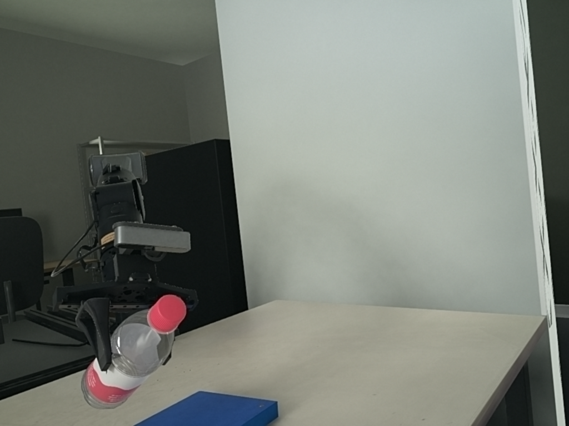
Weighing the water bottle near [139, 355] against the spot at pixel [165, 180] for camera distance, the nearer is the water bottle near [139, 355].
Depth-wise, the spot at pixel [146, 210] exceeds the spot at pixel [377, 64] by fifty-three centimetres.
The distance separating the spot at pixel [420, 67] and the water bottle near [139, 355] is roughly eighty-nine centimetres.
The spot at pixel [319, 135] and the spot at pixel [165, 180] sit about sixty centimetres from each other.
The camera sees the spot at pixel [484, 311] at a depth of one hundred two centimetres.
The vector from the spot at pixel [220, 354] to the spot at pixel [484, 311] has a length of fifty-eight centimetres.
